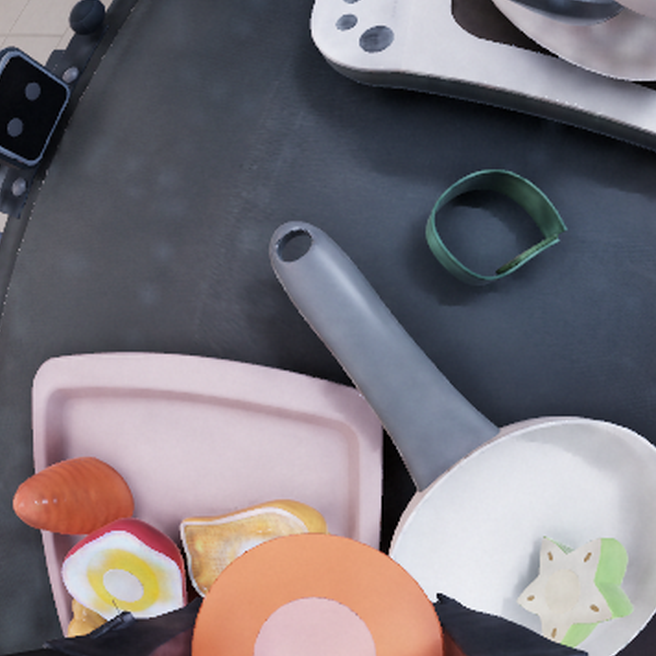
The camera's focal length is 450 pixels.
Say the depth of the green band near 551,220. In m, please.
Approximately 0.146 m

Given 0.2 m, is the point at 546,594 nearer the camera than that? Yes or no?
Yes

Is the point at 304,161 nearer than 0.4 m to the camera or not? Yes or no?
Yes

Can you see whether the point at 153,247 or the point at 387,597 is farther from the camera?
The point at 153,247

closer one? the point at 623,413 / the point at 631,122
The point at 631,122

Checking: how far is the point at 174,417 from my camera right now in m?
Approximately 0.171 m

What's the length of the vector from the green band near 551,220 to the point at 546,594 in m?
Approximately 0.141 m

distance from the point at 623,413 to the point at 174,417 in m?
Approximately 0.182 m

